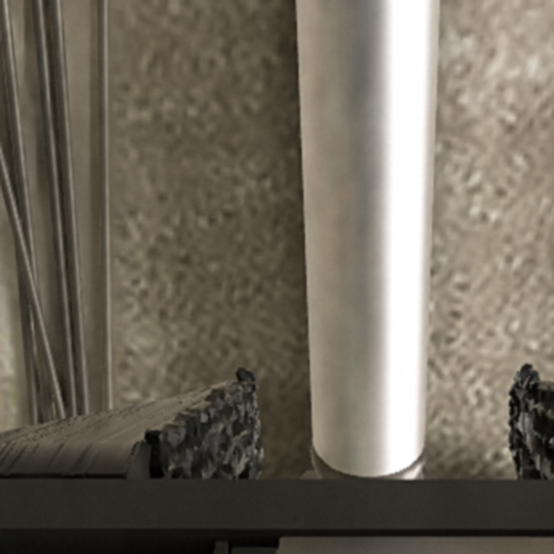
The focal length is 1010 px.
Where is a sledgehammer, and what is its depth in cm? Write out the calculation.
Pixel: (373, 199)
Endpoints: (305, 239), (431, 239)
Size in the image = 431 - 305 = 126 px
Physical size ≈ 2.3 cm
Depth = focal length · physical size / size in the image = 1010 · 2.3 / 126 = 18.4 cm
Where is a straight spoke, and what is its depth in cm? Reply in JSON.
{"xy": [106, 381], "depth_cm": 21.7}
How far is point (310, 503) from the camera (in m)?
0.09
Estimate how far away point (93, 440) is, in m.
0.10
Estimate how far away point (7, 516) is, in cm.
8.8
